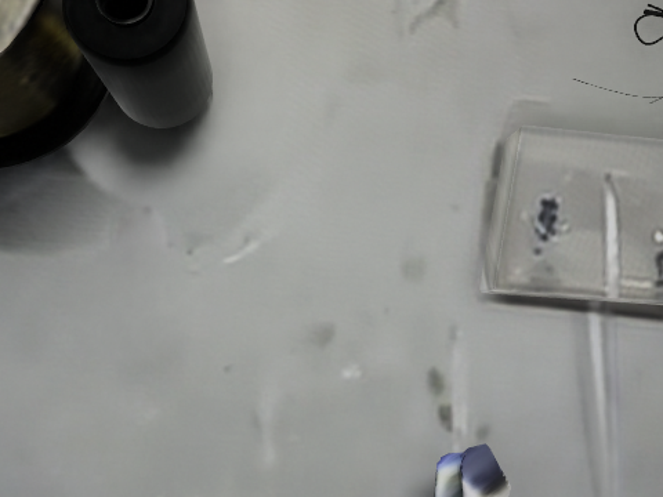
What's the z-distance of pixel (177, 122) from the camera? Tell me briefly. Looks like 21.9 centimetres.
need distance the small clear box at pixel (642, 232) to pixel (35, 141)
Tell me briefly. Roughly 17.3 centimetres.
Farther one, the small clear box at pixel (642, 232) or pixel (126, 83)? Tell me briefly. Probably the small clear box at pixel (642, 232).
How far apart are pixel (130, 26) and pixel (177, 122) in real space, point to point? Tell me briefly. Best guess: 5.1 centimetres.
